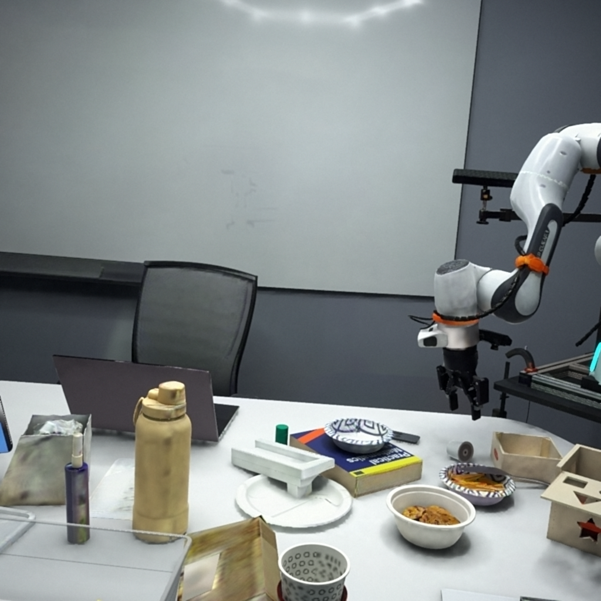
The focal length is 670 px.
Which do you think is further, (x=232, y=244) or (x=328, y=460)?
(x=232, y=244)

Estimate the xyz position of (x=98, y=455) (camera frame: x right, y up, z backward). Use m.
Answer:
(-0.433, -0.332, -1.431)

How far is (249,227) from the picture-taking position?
277.5cm

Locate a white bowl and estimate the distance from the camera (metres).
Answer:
(425, 536), 1.125 metres

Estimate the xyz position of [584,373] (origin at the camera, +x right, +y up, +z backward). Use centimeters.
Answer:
(81.0, -20.8, -189.8)

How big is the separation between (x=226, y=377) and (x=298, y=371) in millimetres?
527

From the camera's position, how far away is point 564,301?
2.831m

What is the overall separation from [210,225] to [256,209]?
0.203 m

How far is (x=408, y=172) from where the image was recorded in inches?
107.25

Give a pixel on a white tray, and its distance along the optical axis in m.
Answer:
[290, 463], 1.306 m

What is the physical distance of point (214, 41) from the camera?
2.646 meters

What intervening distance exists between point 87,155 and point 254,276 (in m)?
0.910

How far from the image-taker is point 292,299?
2.851 meters

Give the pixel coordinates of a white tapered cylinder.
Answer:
[465, 452]

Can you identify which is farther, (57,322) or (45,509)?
(57,322)

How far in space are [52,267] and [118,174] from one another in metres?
0.491

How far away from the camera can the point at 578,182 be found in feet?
8.992

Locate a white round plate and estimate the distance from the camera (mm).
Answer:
(283, 506), 1258 mm

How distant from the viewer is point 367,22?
103.24 inches

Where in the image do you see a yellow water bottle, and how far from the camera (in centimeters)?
(169, 483), 109.5 centimeters

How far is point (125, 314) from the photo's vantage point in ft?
9.438

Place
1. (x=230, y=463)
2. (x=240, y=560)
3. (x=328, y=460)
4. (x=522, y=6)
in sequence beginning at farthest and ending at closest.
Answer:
(x=522, y=6) > (x=230, y=463) > (x=328, y=460) > (x=240, y=560)
